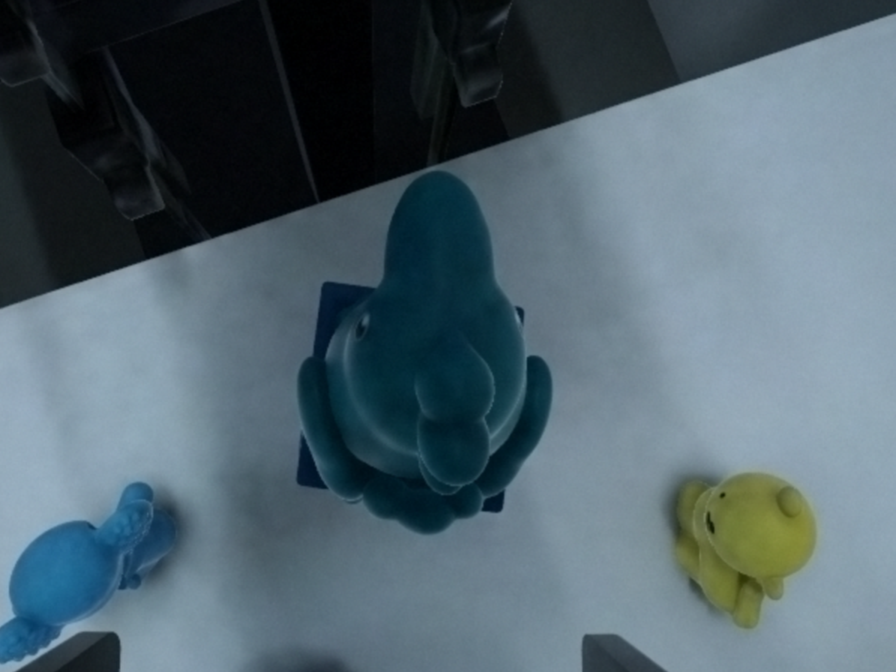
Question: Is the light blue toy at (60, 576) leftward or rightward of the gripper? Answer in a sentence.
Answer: The light blue toy at (60, 576) is positioned to the gripper's left.

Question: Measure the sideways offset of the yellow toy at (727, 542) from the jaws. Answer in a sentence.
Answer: The left-right offset of the yellow toy at (727, 542) with respect to the end effector is 15.0 centimeters right.

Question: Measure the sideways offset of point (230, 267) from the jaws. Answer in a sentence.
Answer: Relative to the jaws, the side-to-side position of point (230, 267) is 7.6 centimeters left.

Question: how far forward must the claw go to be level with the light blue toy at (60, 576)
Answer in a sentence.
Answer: Along where the gripper points, the separation between its tips and the light blue toy at (60, 576) is 10.1 centimeters.

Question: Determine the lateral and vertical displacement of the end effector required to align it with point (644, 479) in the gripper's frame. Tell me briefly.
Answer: Go 14.4 centimeters right and 2.7 centimeters up.

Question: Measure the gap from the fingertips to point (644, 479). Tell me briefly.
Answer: The distance from the fingertips to point (644, 479) is 24.0 centimeters.

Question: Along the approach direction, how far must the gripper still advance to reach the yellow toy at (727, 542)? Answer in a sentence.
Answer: The gripper's remaining advance to be level with the yellow toy at (727, 542) is 12.7 centimeters.

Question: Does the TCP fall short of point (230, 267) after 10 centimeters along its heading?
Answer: Yes.

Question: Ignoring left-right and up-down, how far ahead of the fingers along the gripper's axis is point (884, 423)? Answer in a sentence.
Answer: The along-axis distance from the fingertips to point (884, 423) works out to 18.9 centimeters.

